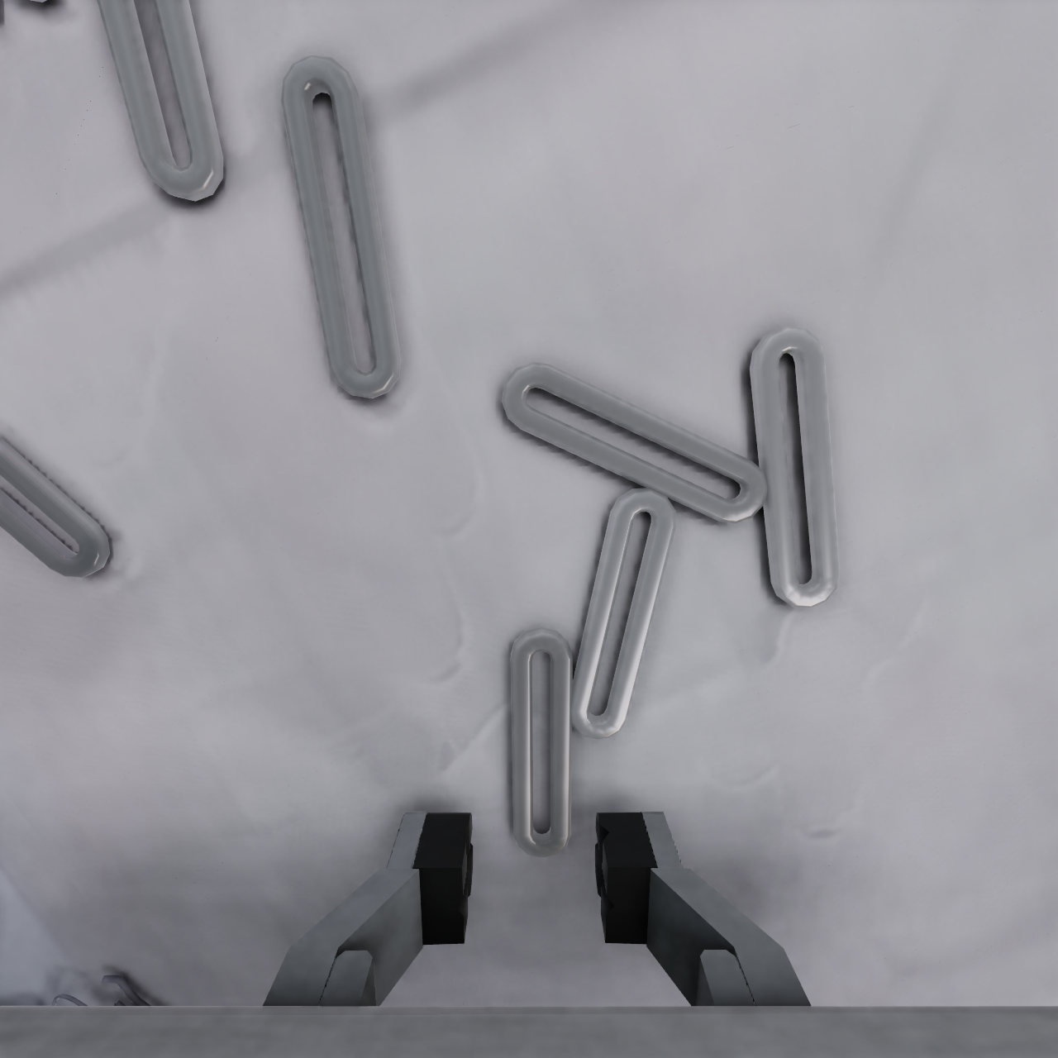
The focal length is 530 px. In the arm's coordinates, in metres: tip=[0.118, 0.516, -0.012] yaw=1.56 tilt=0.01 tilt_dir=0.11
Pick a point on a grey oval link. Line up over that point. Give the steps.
Grey oval link: at (768, 358)
Going straight down, the gripper lands at: (533, 798)
Gap right in the picture: about 0.046 m
Gap up in the picture: about 0.104 m
Picture right, in the arm's axes = (cos(yaw), sin(yaw)) = (cos(1.56), sin(1.56)) = (0.011, 1.000)
Picture up, in the arm's axes = (-sin(yaw), cos(yaw)) = (-1.000, 0.011)
Move = gap right * picture right + gap up * picture up = 0.046 * (0.011, 1.000) + 0.104 * (-1.000, 0.011) = (-0.103, 0.047) m
New position = tip + move = (0.118, 0.516) + (-0.103, 0.047) = (0.015, 0.563) m
Length of the move = sqrt((-0.103)^2 + 0.047^2) = 0.113 m
Lined up to begin with (within 0.02 m)? 0.113 >= 0.02, so no
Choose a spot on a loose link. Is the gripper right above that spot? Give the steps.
Loose link: at (98, 548)
Going straight down, the gripper lands at: (533, 798)
Gap right in the picture: about -0.094 m
Gap up in the picture: about 0.064 m
Picture right, in the arm's axes = (cos(yaw), sin(yaw)) = (cos(1.56), sin(1.56)) = (0.011, 1.000)
Picture up, in the arm's axes = (-sin(yaw), cos(yaw)) = (-1.000, 0.011)
Move = gap right * picture right + gap up * picture up = -0.094 * (0.011, 1.000) + 0.064 * (-1.000, 0.011) = (-0.065, -0.093) m
New position = tip + move = (0.118, 0.516) + (-0.065, -0.093) = (0.053, 0.423) m
Length of the move = sqrt((-0.065)^2 + (-0.093)^2) = 0.113 m
Lined up (within 0.02 m)? 0.113 >= 0.02, so no
